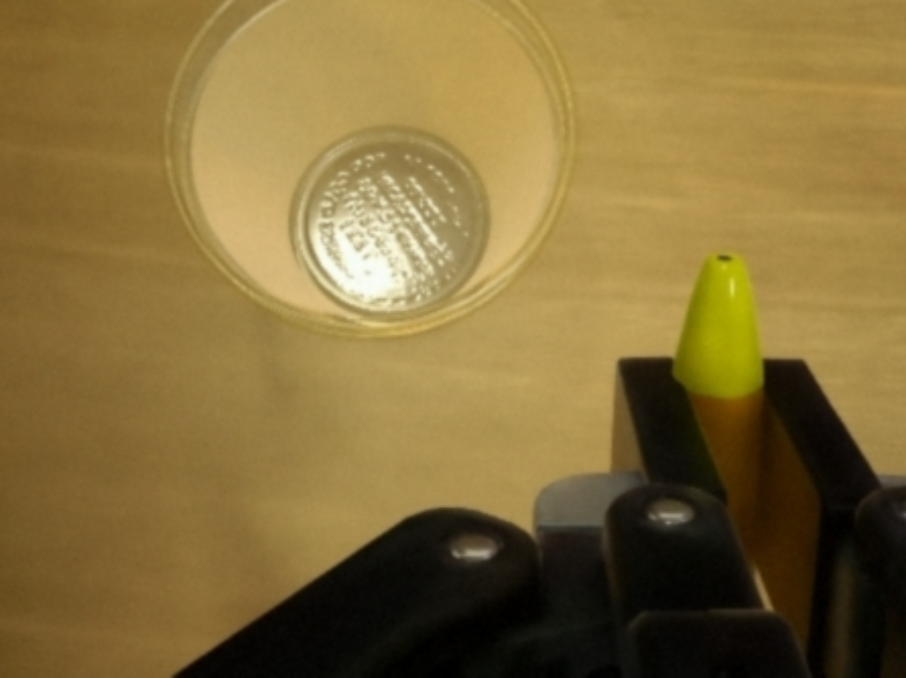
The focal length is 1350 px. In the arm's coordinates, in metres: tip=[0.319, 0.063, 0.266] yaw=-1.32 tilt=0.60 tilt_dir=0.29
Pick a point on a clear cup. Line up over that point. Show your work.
Clear cup: at (336, 126)
Where the gripper would land: (589, 537)
Error right in the image ≈ -0.068 m
Error up in the image ≈ 0.109 m
Image right, in the arm's axes = (cos(yaw), sin(yaw)) = (cos(-1.32), sin(-1.32)) = (0.248, -0.969)
Image up, in the arm's axes = (-sin(yaw), cos(yaw)) = (0.969, 0.248)
Move = error right · image right + error up · image up = -0.068 · (0.248, -0.969) + 0.109 · (0.969, 0.248) = (0.089, 0.093) m
New position = tip + move = (0.319, 0.063) + (0.089, 0.093) = (0.408, 0.156) m
Distance to move = √(0.089² + 0.093²) = 0.129 m
Already lined up (within 0.02 m)? 0.129 ≥ 0.02, so no
